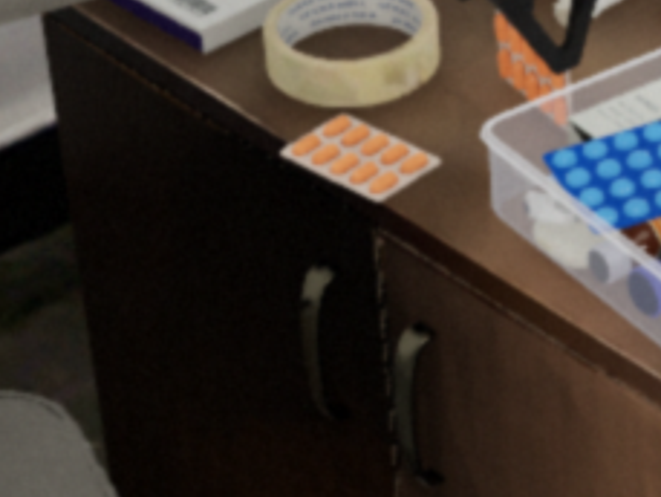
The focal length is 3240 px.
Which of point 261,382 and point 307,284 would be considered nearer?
point 307,284

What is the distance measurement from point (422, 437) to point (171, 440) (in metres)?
0.28

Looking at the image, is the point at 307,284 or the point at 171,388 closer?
the point at 307,284

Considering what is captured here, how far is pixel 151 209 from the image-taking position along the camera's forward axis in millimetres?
1828

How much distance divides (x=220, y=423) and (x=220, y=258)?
0.419ft

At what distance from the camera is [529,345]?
1.56m

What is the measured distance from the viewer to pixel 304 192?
1.68 meters

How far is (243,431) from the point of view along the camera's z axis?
6.075 ft

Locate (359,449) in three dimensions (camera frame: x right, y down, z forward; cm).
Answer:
(1.6, 10.8, 174.9)

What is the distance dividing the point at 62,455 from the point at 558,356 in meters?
0.30

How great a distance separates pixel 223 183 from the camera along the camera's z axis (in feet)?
5.73

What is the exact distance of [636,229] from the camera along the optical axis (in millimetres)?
1527

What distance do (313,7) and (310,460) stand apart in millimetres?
254

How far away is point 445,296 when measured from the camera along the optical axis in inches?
63.34

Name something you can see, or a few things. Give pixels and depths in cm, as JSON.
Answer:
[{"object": "orange pill strip", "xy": [344, 143], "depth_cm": 165.7}]

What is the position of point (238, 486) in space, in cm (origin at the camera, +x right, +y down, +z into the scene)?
(-5.4, 13.8, 188.8)

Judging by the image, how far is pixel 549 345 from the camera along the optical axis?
1.55 meters
